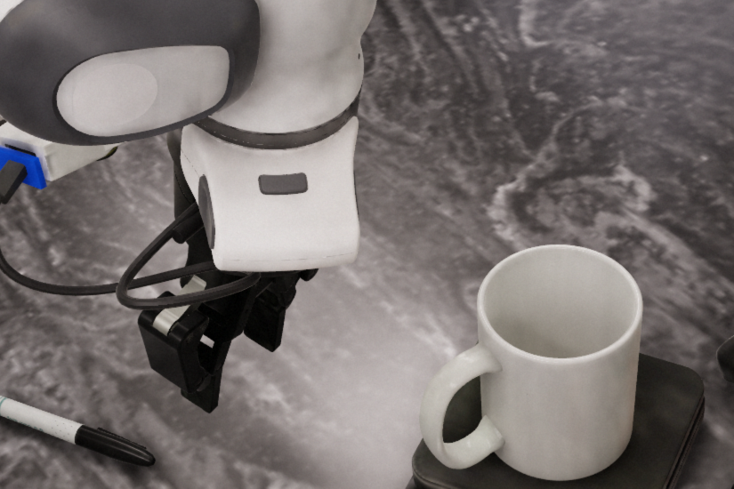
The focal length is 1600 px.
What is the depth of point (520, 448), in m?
0.82
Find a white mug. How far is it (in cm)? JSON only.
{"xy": [548, 365], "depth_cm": 76.9}
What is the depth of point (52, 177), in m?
0.74
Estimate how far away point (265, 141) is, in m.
0.70
